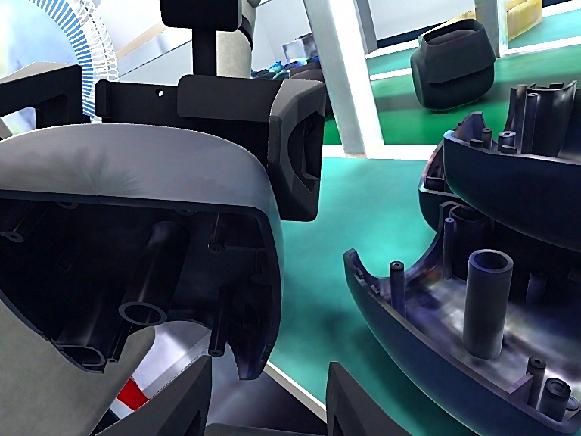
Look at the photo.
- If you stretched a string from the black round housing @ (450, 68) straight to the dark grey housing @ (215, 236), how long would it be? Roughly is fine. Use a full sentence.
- The actual distance between the black round housing @ (450, 68) and the dark grey housing @ (215, 236) is close to 0.50 m.
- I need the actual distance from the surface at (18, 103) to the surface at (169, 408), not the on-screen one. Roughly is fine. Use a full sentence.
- From the surface at (18, 103) to the surface at (169, 408) it is 0.12 m.
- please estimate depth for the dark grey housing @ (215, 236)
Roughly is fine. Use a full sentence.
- Measured from the camera, the dark grey housing @ (215, 236) is 0.11 m away.
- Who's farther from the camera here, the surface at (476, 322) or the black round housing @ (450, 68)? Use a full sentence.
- Of the surface at (476, 322) and the black round housing @ (450, 68), the more remote from the camera is the black round housing @ (450, 68).
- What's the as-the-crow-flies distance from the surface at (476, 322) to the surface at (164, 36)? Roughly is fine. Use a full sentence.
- The real-world distance between the surface at (476, 322) and the surface at (164, 36) is approximately 1.73 m.
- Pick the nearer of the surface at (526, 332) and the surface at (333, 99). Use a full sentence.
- The nearer to the camera, of the surface at (526, 332) and the surface at (333, 99), is the surface at (526, 332).
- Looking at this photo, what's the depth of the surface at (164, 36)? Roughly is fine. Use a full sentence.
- In this image, the depth of the surface at (164, 36) is roughly 1.54 m.
